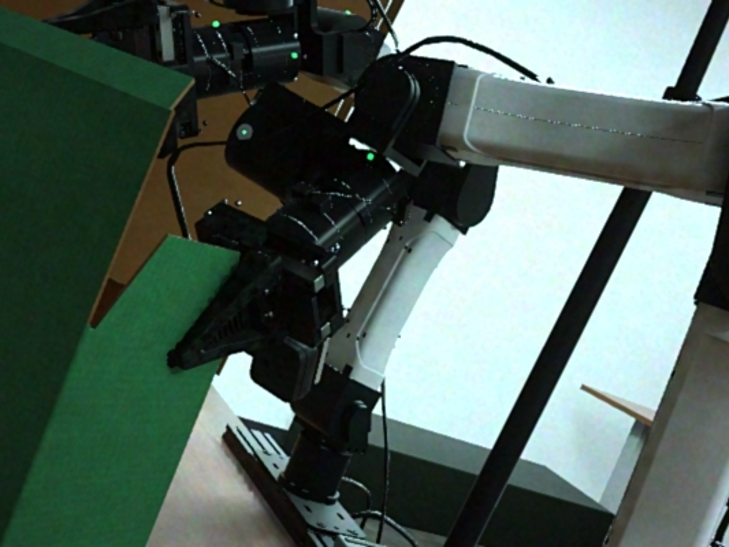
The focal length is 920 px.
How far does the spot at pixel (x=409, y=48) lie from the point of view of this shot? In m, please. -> 0.600
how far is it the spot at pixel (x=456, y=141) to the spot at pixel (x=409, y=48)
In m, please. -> 0.068
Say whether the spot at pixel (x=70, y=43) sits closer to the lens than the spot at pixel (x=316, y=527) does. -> Yes
